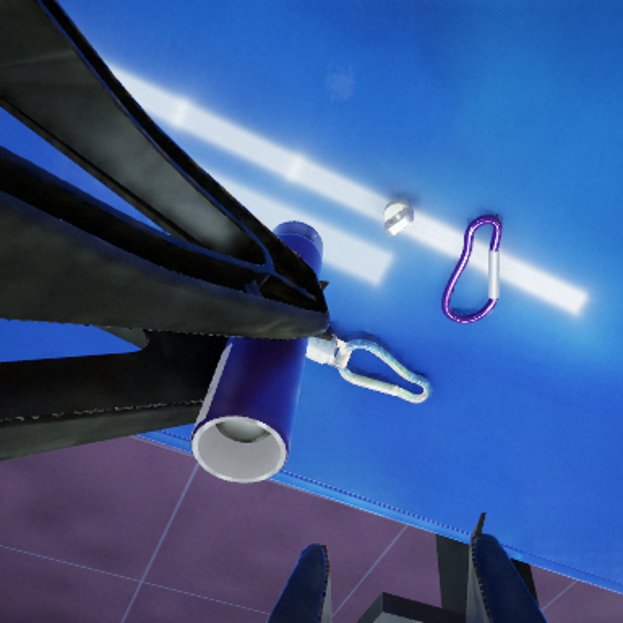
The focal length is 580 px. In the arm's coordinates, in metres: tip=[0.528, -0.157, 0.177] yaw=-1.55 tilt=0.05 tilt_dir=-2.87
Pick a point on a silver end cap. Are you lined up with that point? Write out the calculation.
Silver end cap: pixel (398, 216)
Spot straight below the gripper: (392, 235)
Gap right in the picture ≈ 0.003 m
Gap up in the picture ≈ 0.004 m
Picture right, in the arm's axes = (cos(yaw), sin(yaw)) = (cos(-1.55), sin(-1.55)) = (0.021, -1.000)
Picture up, in the arm's axes = (-sin(yaw), cos(yaw)) = (1.000, 0.021)
Move = gap right × picture right + gap up × picture up = 0.003 × (0.021, -1.000) + 0.004 × (1.000, 0.021) = (0.004, -0.003) m
Target = tip + move = (0.528, -0.157) + (0.004, -0.003) = (0.532, -0.160) m
Distance to move = √(0.004² + (-0.003)²) = 0.005 m
Lined up (within 0.02 m)? 0.005 < 0.02, so yes
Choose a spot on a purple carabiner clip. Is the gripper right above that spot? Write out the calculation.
Purple carabiner clip: pixel (492, 291)
Spot straight below the gripper: (392, 235)
Gap right in the picture ≈ 0.039 m
Gap up in the picture ≈ -0.029 m
Picture right, in the arm's axes = (cos(yaw), sin(yaw)) = (cos(-1.55), sin(-1.55)) = (0.021, -1.000)
Picture up, in the arm's axes = (-sin(yaw), cos(yaw)) = (1.000, 0.021)
Move = gap right × picture right + gap up × picture up = 0.039 × (0.021, -1.000) + (-0.029) × (1.000, 0.021) = (-0.028, -0.040) m
Target = tip + move = (0.528, -0.157) + (-0.028, -0.040) = (0.500, -0.197) m
Distance to move = √((-0.028)² + (-0.040)²) = 0.049 m
Lined up (within 0.02 m)? 0.049 ≥ 0.02, so no
